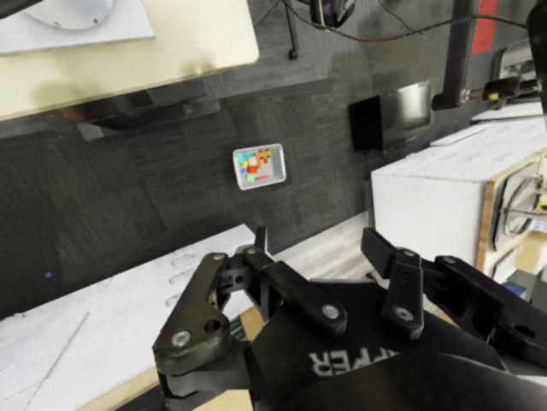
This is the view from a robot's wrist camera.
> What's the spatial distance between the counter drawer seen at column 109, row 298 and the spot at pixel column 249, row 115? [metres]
Estimated: 1.20 metres.
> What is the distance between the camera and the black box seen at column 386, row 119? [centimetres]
Estimated at 135 centimetres.
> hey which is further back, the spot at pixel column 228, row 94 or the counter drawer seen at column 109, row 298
The spot at pixel column 228, row 94 is the more distant one.
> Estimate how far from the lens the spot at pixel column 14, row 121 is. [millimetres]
Approximately 865 millimetres.
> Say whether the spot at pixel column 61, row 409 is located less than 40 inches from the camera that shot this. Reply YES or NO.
YES
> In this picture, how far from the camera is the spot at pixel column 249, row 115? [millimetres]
Maybe 1256 millimetres.
